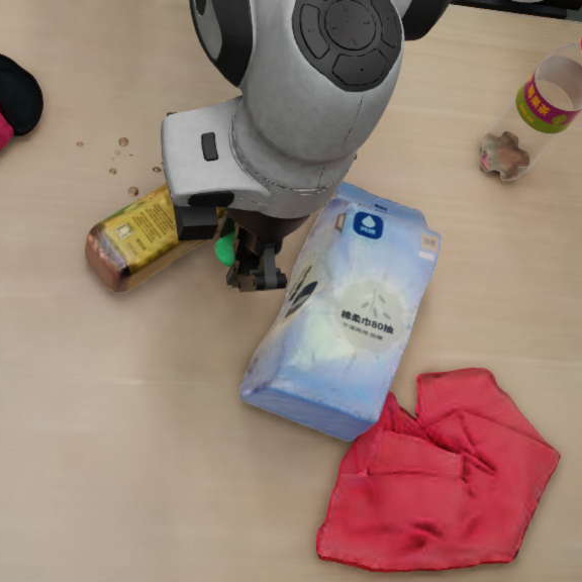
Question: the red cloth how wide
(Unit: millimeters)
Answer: Approx. 184 millimeters

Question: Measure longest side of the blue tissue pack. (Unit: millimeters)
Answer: Approx. 245 millimeters

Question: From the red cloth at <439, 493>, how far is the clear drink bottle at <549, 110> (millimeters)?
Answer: Approx. 382 millimeters

